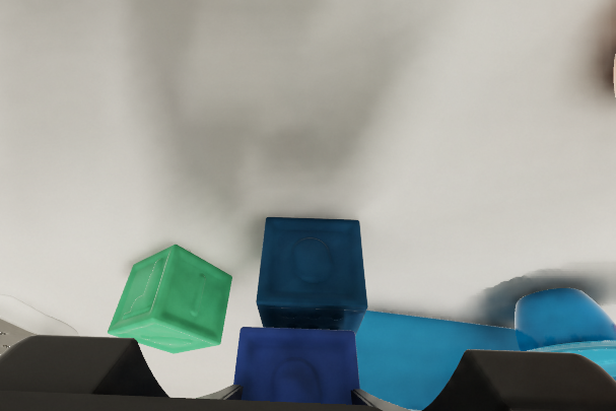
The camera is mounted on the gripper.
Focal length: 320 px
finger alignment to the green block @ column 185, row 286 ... left: 74 millimeters; up: 13 millimeters
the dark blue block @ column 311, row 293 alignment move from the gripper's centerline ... right: 7 millimeters; up: 39 millimeters
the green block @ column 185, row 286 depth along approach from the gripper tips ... 65 millimeters
